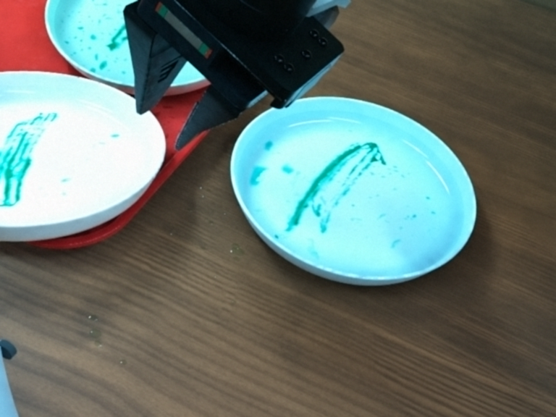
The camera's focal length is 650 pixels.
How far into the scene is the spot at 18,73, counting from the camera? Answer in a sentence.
In camera coordinates, the spot at 18,73 has a depth of 507 mm.

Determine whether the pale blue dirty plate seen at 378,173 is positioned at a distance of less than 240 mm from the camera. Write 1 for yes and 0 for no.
0

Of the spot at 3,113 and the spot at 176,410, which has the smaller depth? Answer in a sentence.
In the depth comparison of the spot at 3,113 and the spot at 176,410, the closer one is the spot at 176,410.

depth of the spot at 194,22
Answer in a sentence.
The image puts the spot at 194,22 at a depth of 300 mm.

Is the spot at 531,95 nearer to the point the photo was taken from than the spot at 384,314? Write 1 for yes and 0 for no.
0

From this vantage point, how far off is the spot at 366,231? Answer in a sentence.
Looking through the camera, the spot at 366,231 is about 478 mm away.

